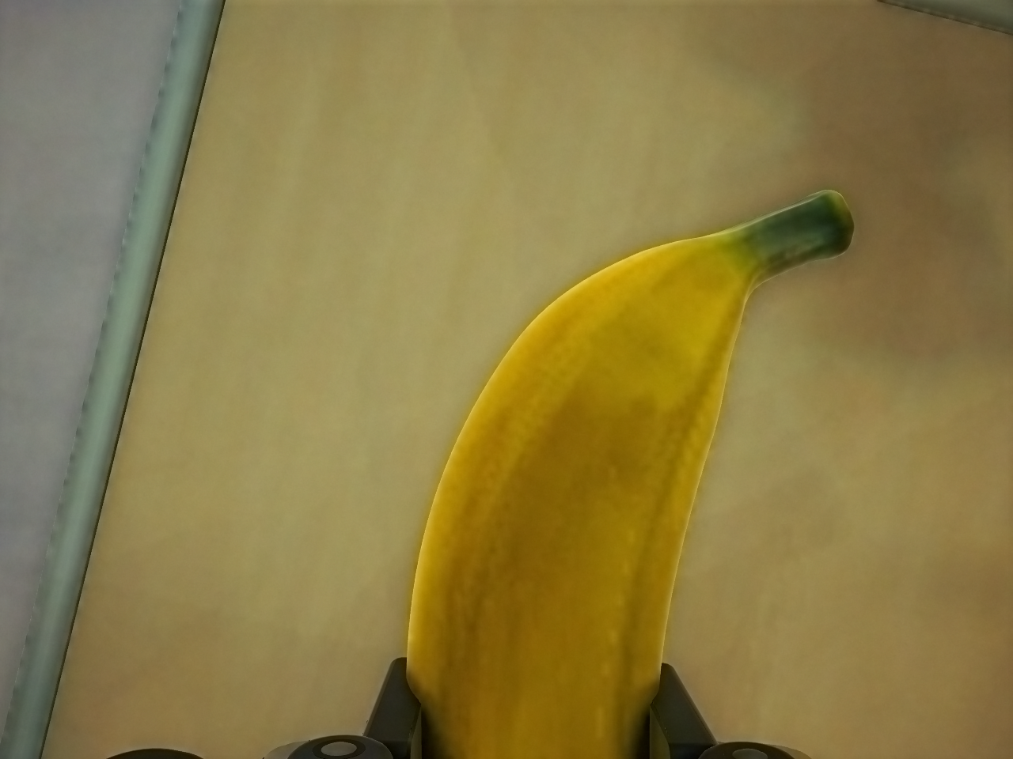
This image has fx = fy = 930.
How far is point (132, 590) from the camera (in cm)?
19.6
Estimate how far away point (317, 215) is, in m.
0.197
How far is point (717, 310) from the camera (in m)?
0.133
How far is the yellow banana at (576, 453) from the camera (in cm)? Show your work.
True size ≈ 3.4 cm
Edges: (470, 412), (694, 500)
Size in the image = sqrt((694 - 470)^2 + (500 - 412)^2) = 241 px
Distance from the camera = focal length * true size / size in the image = 930 * 3.4 / 241 = 13.1 cm
